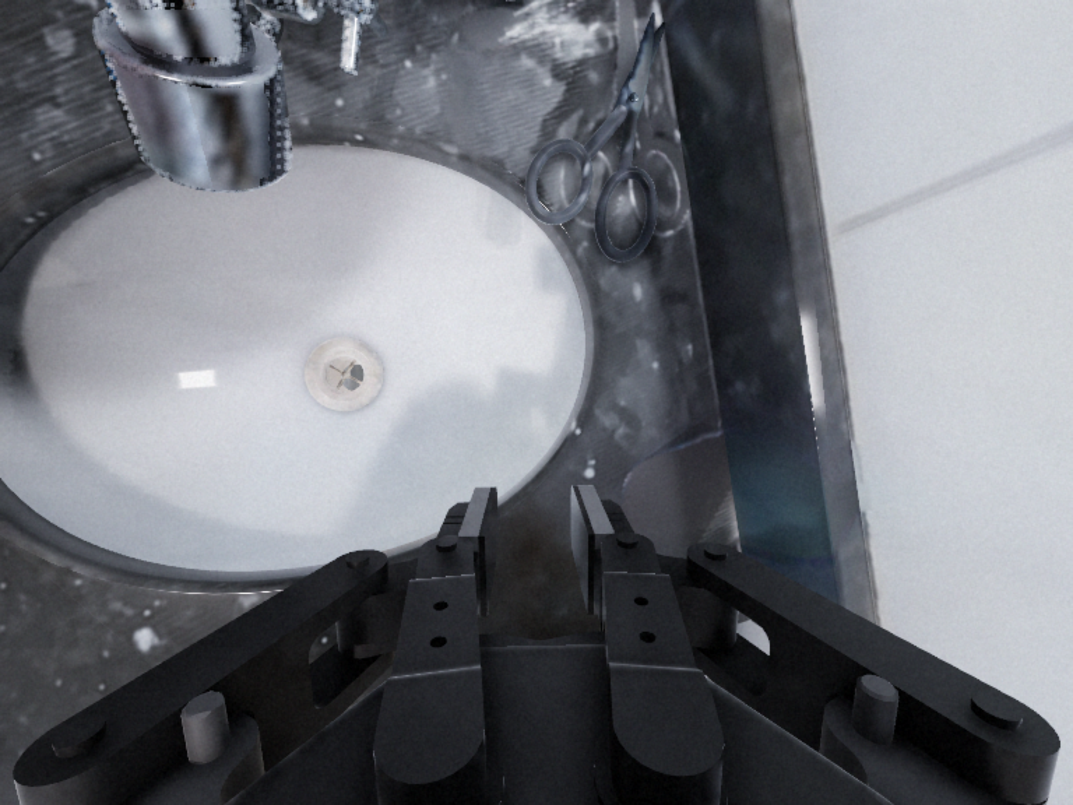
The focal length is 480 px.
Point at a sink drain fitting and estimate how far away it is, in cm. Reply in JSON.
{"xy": [317, 364], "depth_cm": 36.4}
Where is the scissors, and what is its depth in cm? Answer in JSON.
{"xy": [621, 112], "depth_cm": 28.7}
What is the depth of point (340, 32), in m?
0.255
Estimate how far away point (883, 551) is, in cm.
23.7
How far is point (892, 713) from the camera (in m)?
0.067
